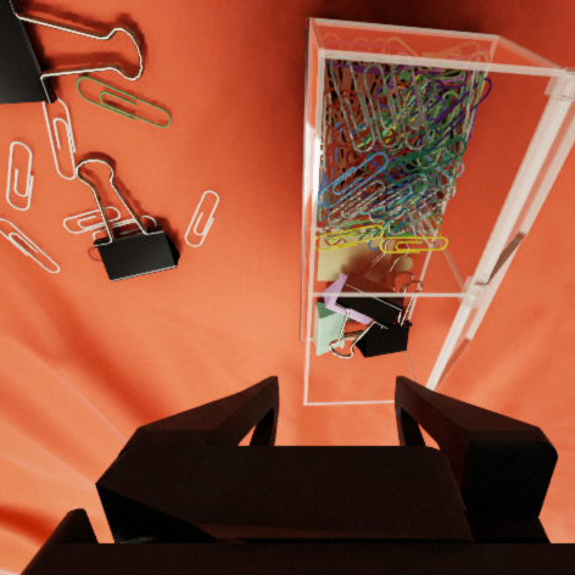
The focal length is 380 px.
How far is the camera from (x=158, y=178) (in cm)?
18.0

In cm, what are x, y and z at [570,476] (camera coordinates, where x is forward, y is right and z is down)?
(39.7, 34.8, 23.2)

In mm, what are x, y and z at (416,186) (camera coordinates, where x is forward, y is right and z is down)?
(171, 59, -43)

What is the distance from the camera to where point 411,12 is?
0.141 metres

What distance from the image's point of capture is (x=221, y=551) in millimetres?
57

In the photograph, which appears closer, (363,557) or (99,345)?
(363,557)

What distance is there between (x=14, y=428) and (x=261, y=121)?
0.266 metres

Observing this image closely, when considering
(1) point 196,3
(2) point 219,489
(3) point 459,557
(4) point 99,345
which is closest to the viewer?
(3) point 459,557

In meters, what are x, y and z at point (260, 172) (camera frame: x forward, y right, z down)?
(0.177, -0.009, -0.048)

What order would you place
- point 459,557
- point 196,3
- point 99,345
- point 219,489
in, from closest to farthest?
point 459,557
point 219,489
point 196,3
point 99,345

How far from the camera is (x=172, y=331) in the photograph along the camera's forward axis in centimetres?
23.7

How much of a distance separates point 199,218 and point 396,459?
5.81 inches

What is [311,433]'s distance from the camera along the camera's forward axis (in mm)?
282

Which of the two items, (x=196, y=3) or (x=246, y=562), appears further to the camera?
(x=196, y=3)

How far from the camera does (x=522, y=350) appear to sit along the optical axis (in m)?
0.250

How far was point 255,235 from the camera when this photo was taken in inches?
7.74

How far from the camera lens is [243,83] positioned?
15.6 cm

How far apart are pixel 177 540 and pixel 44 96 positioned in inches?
6.01

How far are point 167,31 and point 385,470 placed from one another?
15.5 cm

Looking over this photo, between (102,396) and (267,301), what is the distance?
122 millimetres

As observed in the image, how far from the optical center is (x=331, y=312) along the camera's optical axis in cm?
22.0

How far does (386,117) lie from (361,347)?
0.124 meters
